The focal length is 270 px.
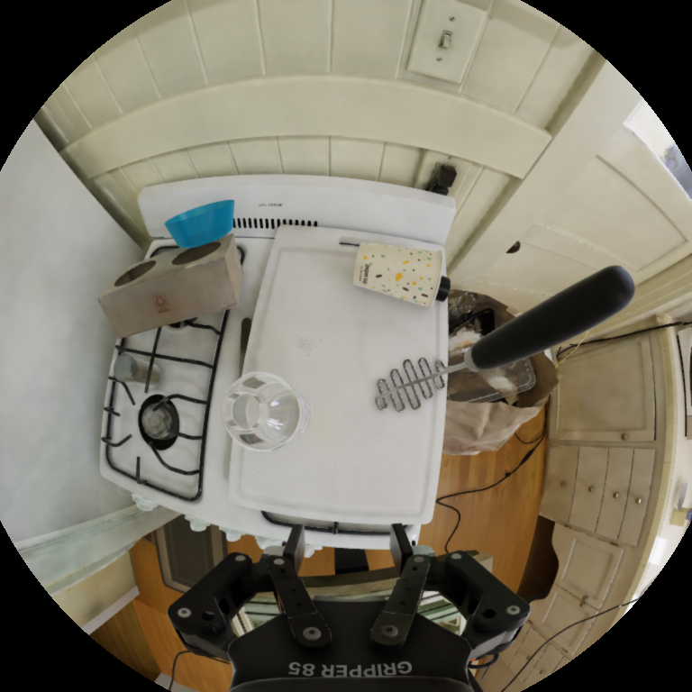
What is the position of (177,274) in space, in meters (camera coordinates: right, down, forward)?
(-0.218, -0.092, 0.289)

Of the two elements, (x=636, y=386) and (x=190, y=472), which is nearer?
(x=190, y=472)

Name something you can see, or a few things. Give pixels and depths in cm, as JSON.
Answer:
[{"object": "potato masher", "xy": [584, 305], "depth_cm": 7.3}, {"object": "cupboard door", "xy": [602, 375], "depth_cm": 89.1}, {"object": "cabinet door", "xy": [566, 550], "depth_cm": 78.4}, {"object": "blue plastic container", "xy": [186, 223], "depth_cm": 29.9}, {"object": "patterned white cup", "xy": [407, 266], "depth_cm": 32.1}, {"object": "stove grate", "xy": [125, 440], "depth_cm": 32.0}]

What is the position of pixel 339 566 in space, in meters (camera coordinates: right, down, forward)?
(-0.016, 0.538, 0.496)

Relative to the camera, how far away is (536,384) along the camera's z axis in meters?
0.516

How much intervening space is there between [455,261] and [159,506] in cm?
105.9

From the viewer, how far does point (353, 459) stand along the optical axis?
32.7 centimetres

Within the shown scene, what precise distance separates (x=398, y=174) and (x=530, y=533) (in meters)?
1.996

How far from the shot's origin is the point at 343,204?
1.270 ft

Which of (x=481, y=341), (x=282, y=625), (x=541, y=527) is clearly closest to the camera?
(x=282, y=625)

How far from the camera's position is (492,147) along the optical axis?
0.881 ft

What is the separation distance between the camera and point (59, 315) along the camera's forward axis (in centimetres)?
26.5

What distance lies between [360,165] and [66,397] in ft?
2.179

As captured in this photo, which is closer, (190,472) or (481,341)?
(481,341)

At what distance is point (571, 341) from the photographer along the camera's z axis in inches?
42.89

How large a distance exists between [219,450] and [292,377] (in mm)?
171

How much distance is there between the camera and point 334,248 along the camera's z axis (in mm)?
405

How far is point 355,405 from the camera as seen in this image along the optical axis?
0.346 metres
